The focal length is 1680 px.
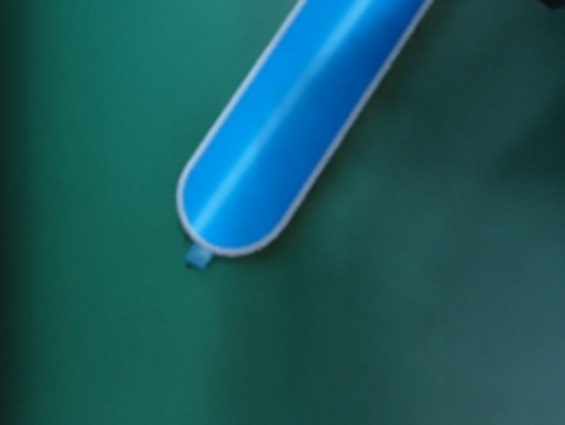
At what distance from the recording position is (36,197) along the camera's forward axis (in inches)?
8.22

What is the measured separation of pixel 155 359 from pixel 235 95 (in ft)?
0.111

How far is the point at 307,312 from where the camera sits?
0.661 feet

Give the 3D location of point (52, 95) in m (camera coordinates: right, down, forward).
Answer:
(-0.029, -0.015, 0.213)

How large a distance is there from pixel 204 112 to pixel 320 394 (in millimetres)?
39

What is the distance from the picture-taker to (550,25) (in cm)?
21.1

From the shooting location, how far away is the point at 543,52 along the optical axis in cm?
21.0

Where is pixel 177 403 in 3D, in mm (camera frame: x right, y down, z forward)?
(-12, 22, 199)

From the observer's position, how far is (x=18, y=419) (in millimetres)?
200

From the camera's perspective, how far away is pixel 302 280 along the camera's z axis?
20.3 cm

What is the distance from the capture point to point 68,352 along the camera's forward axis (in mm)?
202

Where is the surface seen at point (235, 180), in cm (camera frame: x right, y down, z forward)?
(-0.6, -0.4, 20.7)

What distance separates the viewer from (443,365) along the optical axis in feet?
0.650

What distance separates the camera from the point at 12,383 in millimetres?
201
